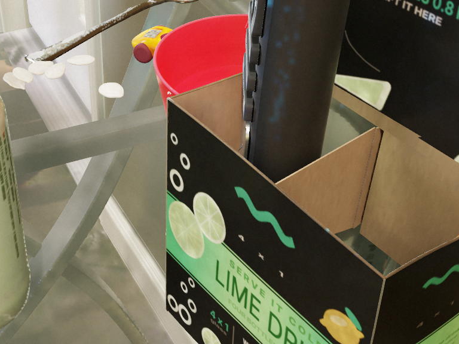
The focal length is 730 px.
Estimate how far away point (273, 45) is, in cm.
21.6
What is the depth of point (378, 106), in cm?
25.7
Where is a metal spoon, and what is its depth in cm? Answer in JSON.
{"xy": [79, 38], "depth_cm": 50.3}
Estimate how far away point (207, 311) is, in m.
0.29
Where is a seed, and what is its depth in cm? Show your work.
Position in the image: (88, 61)
Opposite edges: (66, 61), (95, 58)
Size in the image = √((95 - 66)² + (61 - 58)²) = 29 px
True size ≈ 1.8 cm
Distance from the camera = focal length · true size / size in the image = 730 · 1.8 / 29 = 45.3 cm
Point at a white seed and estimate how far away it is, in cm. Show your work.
Position in the image: (119, 92)
Opposite edges: (98, 90), (123, 90)
Size in the image = 123 - 98 = 25 px
True size ≈ 1.6 cm
Distance from the camera = focal length · true size / size in the image = 730 · 1.6 / 25 = 46.7 cm
